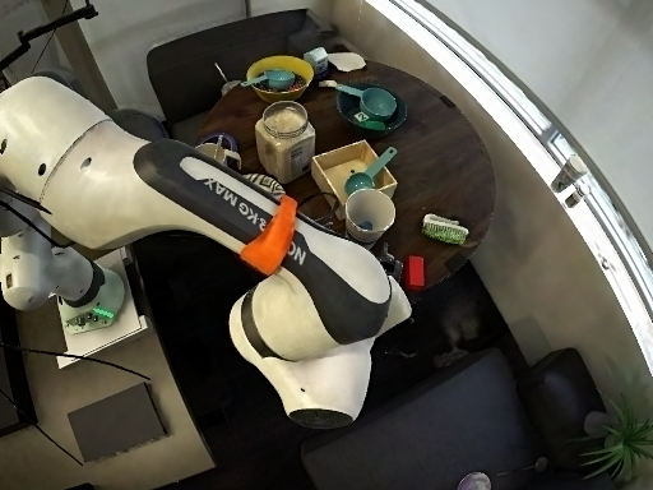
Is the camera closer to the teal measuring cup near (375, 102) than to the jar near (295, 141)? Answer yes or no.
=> no
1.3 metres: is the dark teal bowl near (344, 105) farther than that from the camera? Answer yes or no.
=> no
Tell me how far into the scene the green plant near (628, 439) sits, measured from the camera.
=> 0.788 metres
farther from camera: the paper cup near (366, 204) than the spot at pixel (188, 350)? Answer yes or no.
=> no
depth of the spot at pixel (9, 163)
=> 0.186 metres
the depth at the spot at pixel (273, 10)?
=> 1.743 metres
